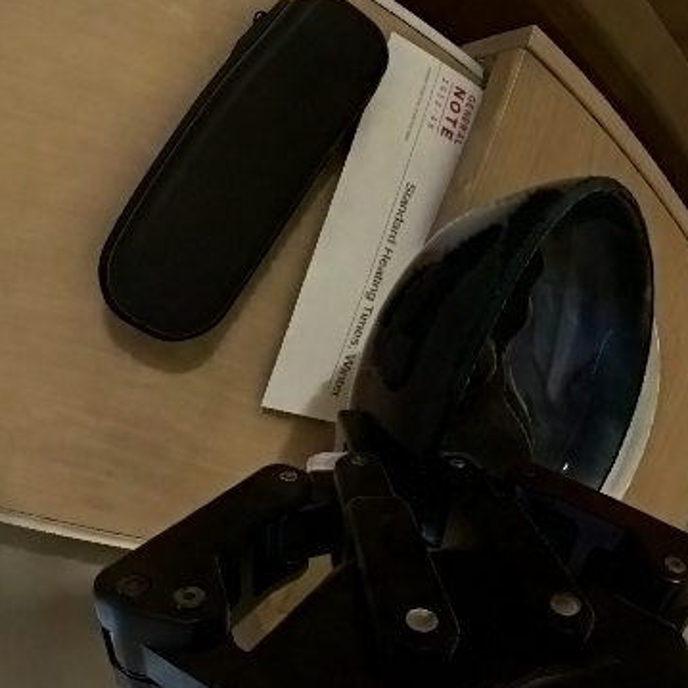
does the camera sit more than 400 mm from point (573, 73)
A: Yes B: No
=> B
Report the depth value at the black glasses case at (179, 230).
A: 1877 mm B: 197 mm C: 885 mm D: 417 mm
=> B
Which is nearer to the camera, would you say: point (271, 545) or point (10, 2)?
A: point (271, 545) B: point (10, 2)
=> A
Is point (138, 673) in front of point (60, 368), as seen from the camera?
A: No B: Yes
=> B
